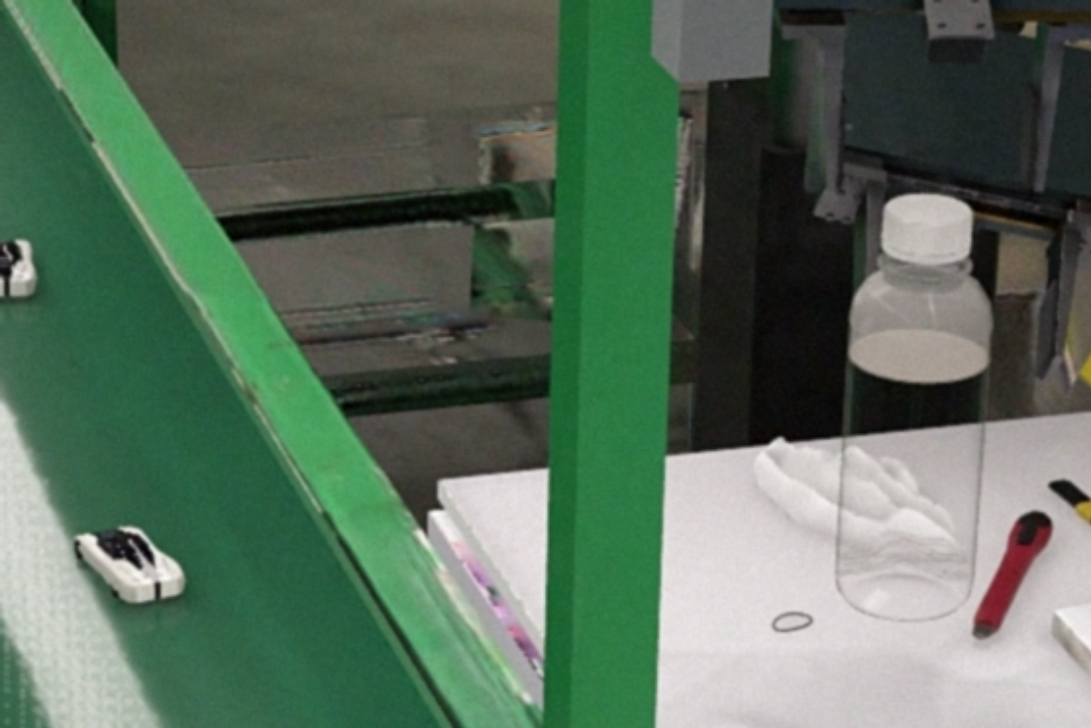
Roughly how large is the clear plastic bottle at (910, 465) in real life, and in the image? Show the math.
Real size ≈ 16.5 cm
Endpoints: (900, 621), (925, 264)
Size in the image = √((925 − 900)² + (621 − 264)²) = 358 px
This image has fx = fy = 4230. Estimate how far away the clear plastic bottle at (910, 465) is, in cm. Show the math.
Distance = focal length × real size / size in the image = 4230 × 16.5 / 358 = 195.0 cm
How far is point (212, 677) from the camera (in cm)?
189.6
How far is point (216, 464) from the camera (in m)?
2.106
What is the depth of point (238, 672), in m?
1.902
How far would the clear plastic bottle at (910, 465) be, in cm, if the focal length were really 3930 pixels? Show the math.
Distance = focal length × real size / size in the image = 3930 × 16.5 / 358 = 181.1 cm
